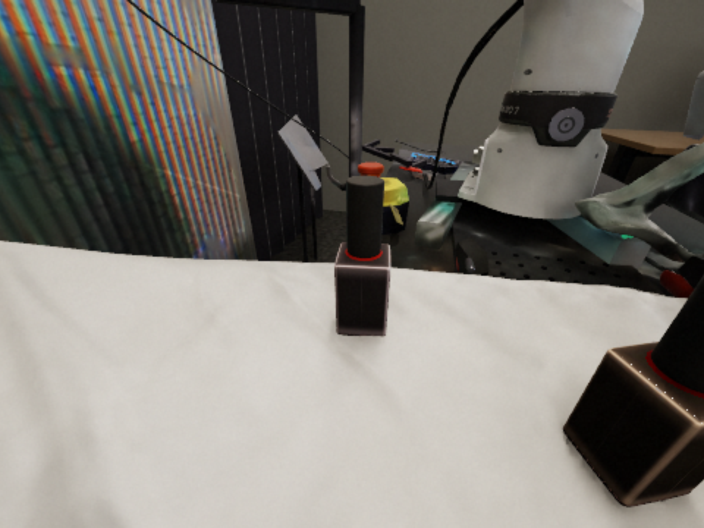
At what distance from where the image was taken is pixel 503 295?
18.1cm

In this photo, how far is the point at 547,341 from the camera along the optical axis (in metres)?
0.154

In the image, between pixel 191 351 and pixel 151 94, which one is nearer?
pixel 191 351

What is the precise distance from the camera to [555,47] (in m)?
0.317

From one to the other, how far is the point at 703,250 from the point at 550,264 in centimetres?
28.2

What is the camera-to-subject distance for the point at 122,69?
0.824 meters

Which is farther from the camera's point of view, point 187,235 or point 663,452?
point 187,235

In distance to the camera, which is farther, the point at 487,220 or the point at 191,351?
the point at 487,220

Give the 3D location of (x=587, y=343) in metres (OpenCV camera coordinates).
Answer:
(0.120, 0.041, 0.152)

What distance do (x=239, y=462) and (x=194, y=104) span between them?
1.251 metres

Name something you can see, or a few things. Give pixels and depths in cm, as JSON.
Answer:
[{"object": "nail polish bottle", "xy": [657, 436], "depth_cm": 8.2}]

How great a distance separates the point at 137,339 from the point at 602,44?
18.53 inches

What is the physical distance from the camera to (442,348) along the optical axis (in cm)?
15.3

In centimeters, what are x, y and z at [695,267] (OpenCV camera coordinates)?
(33.6, 0.3, 29.2)

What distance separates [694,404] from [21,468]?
207mm

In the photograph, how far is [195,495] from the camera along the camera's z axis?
0.098 m

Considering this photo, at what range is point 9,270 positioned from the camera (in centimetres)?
20.8

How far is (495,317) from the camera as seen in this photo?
0.167m
